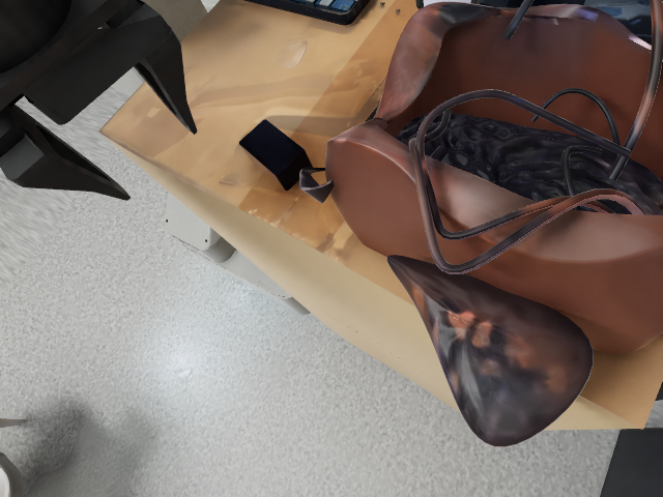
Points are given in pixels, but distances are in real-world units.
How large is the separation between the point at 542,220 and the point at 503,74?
0.505ft

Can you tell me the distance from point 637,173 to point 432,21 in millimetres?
161

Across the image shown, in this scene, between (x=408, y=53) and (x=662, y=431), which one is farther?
(x=662, y=431)

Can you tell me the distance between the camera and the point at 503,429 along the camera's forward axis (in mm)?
197

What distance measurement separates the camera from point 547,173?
262 millimetres

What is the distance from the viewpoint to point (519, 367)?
7.97 inches

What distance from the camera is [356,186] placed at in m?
0.261

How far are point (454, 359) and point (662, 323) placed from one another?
117mm

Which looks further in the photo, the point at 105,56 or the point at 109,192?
the point at 109,192

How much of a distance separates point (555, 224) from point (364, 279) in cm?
16.4

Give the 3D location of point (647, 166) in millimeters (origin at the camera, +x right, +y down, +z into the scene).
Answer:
(205, -53, 262)

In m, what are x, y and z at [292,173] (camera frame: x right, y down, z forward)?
(-0.034, -0.066, 0.356)

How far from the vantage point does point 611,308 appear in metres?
0.210

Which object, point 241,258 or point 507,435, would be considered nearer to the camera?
point 507,435

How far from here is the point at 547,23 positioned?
24.0 cm

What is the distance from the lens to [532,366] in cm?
20.2

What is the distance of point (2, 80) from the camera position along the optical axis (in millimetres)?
167

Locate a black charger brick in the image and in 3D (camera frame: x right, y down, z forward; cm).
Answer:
[270,156], at (-5.3, -8.0, 35.5)

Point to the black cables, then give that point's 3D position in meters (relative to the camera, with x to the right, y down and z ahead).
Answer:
[532,155], at (0.134, -0.062, 0.270)
